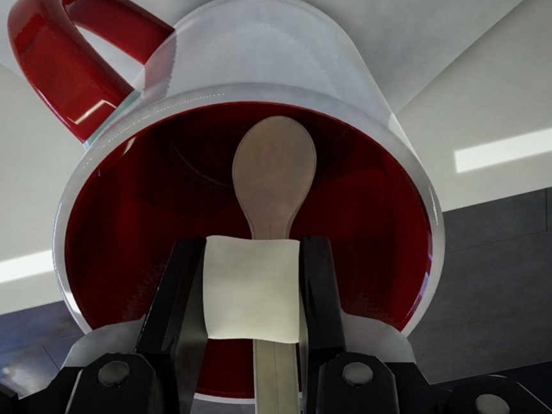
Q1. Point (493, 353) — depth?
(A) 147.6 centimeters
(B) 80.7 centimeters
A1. (A)

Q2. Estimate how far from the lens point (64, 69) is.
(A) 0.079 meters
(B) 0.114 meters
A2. (B)

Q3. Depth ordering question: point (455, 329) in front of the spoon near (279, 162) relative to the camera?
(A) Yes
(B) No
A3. (B)

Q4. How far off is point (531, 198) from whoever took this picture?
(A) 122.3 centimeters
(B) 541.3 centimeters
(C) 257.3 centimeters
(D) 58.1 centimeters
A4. (A)

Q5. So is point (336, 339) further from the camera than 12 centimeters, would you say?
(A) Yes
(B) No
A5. (B)

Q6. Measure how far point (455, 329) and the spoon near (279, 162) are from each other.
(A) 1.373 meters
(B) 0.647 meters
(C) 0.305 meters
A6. (A)

